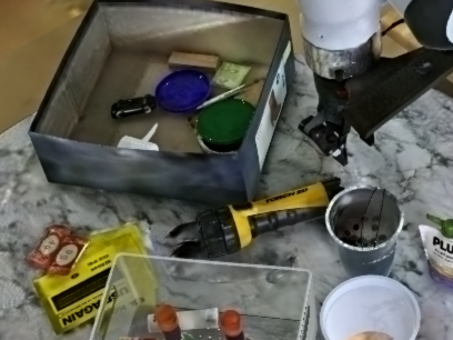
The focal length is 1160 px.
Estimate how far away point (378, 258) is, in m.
1.453
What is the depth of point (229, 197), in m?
1.611
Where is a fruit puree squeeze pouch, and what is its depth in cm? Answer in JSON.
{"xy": [442, 255], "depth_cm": 146.4}
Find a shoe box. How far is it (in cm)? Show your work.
Location: (72, 119)
Edge pixels: (52, 80), (281, 111)
Size in the image = sqrt((281 - 52)^2 + (111 - 80)^2) = 231 px
True size: about 33.5 cm
Distance from the camera = focal length * true size / size in the image = 1160 * 33.5 / 231 = 168.2 cm
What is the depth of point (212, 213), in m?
1.553
